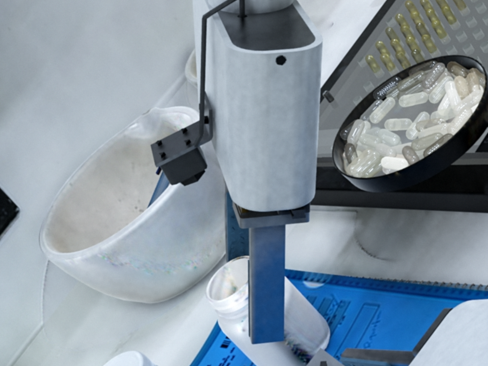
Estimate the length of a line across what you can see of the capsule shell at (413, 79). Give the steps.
Real span ≈ 2.2 cm
Edges: (397, 88), (426, 73)
Apparent span = √((426 - 397)² + (88 - 73)²) = 33 px
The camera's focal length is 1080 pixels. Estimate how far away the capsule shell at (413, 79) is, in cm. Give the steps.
Distance from the camera = focal length · real span / apparent span = 1080 · 2.2 / 33 = 72.0 cm
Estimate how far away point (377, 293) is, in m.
0.689
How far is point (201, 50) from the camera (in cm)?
56.8
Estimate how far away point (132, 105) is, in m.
1.029
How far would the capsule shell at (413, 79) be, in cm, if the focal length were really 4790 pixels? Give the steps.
Distance from the camera = focal length · real span / apparent span = 4790 · 2.2 / 33 = 319.3 cm
